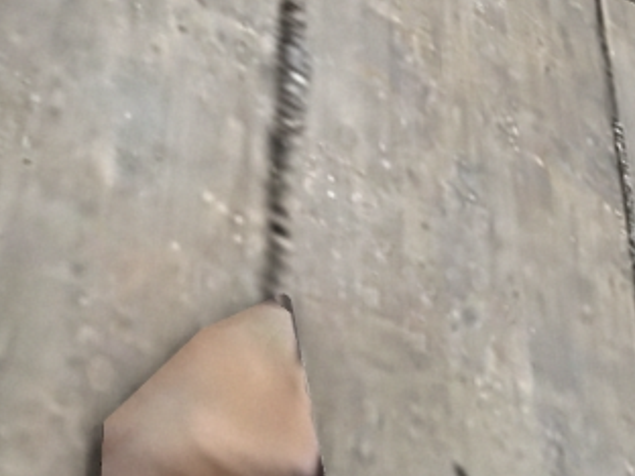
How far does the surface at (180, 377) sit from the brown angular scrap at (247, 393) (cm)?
approx. 1.8 centimeters

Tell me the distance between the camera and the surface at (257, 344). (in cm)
approx. 33.8 centimeters

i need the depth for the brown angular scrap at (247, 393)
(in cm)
approx. 32.7 centimeters

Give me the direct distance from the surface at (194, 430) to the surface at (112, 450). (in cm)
approx. 2.1 centimeters

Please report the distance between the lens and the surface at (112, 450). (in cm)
approx. 30.2 centimeters

